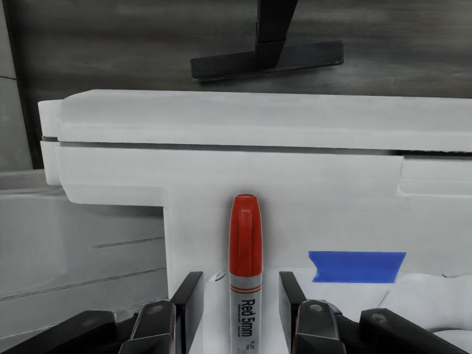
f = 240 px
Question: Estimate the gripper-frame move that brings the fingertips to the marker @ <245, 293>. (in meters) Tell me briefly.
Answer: You'd move 0.002 m to the right, 0.014 m down and 0.026 m forward.

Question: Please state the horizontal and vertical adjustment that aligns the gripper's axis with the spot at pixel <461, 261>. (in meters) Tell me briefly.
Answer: That's 0.151 m to the right and 0.002 m up.

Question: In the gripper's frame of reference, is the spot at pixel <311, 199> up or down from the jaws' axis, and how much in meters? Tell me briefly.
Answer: Jog 0.046 m up.

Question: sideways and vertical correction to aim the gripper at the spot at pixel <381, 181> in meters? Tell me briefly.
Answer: Roughly 0.089 m to the right and 0.058 m up.

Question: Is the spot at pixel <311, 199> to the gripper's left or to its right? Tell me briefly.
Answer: Right, as far as I can tell.

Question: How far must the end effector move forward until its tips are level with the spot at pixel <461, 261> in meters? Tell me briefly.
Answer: Around 0.039 m to go.

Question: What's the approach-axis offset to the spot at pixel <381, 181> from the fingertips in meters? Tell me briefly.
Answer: 0.027 m from the fingertips.

